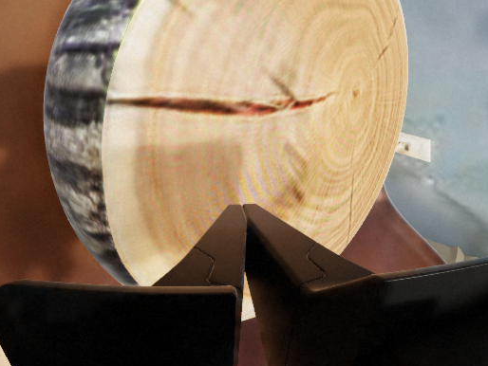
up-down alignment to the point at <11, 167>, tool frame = 23 millimeters down.
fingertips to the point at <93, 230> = 76 millimeters left, 51 millimeters down and 78 millimeters forward.
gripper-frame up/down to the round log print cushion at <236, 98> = 19 millimeters up.
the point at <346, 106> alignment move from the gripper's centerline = 103 millimeters right and 3 millimeters up.
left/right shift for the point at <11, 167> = 141 millimeters left.
